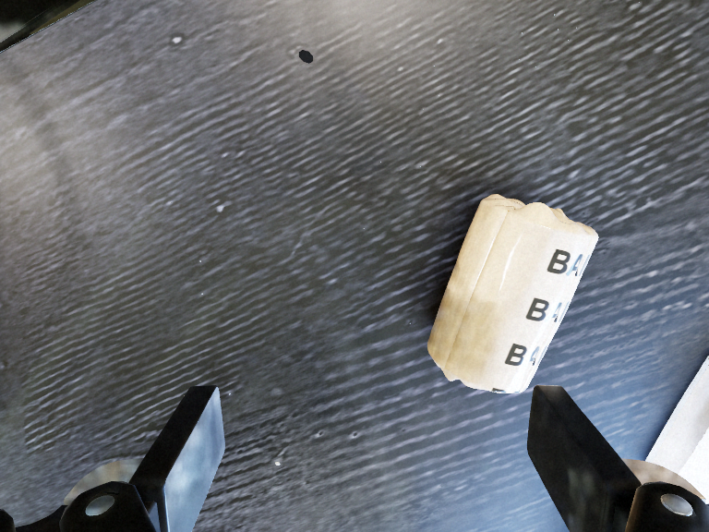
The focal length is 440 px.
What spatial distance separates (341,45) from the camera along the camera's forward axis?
7.60 inches

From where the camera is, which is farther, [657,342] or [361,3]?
[657,342]

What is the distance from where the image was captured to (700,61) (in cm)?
19.9

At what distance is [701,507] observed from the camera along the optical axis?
74 mm

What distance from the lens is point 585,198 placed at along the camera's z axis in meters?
0.214

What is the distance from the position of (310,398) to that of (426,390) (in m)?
0.063

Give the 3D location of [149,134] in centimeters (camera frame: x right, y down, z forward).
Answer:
(-9.3, -6.0, 20.1)

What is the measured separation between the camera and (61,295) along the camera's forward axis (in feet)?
0.722

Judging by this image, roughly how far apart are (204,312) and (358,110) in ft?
0.408

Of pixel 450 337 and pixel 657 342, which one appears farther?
pixel 657 342

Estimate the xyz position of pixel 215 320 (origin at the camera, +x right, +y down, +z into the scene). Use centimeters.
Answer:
(-7.1, 2.8, 22.6)

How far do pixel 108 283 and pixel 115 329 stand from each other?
25 millimetres

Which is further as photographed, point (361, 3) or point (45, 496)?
point (45, 496)

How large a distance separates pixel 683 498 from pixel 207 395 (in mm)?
101

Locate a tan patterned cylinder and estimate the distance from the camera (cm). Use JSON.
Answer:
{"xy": [476, 327], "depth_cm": 18.3}

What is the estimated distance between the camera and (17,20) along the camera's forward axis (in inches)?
29.17

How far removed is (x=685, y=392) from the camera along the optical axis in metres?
0.242

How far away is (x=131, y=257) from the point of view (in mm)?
216
